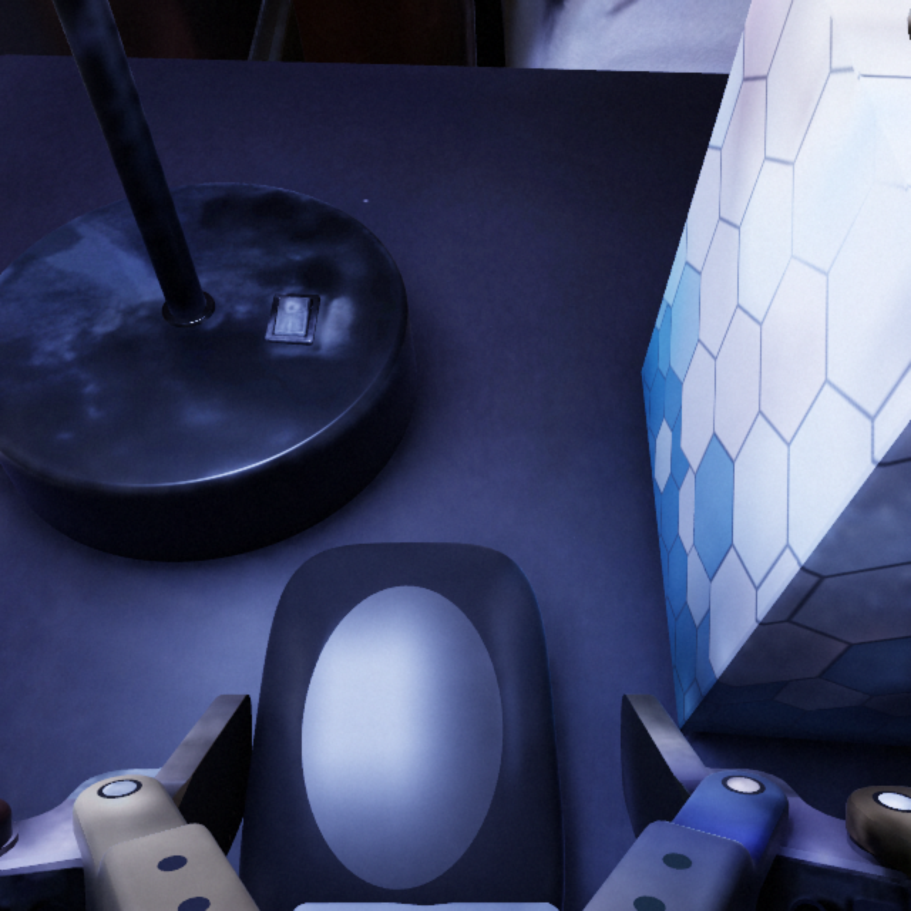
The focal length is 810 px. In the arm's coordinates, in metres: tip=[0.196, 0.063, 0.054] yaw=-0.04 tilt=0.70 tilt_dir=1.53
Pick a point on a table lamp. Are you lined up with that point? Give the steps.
Table lamp: pixel (238, 367)
Where the gripper would land if lowered straight down: (439, 749)
Gap right in the picture: about -0.053 m
Gap up in the picture: about 0.087 m
Picture right, in the arm's axes = (cos(yaw), sin(yaw)) = (cos(-0.04), sin(-0.04)) = (0.999, -0.040)
Picture up, in the arm's axes = (-sin(yaw), cos(yaw)) = (0.040, 0.999)
Move = gap right * picture right + gap up * picture up = -0.053 * (0.999, -0.040) + 0.087 * (0.040, 0.999) = (-0.049, 0.089) m
Target = tip + move = (0.196, 0.063) + (-0.049, 0.089) = (0.147, 0.152) m
Length of the move = sqrt((-0.049)^2 + 0.089^2) = 0.102 m
Lined up (within 0.02 m)? 0.102 >= 0.02, so no
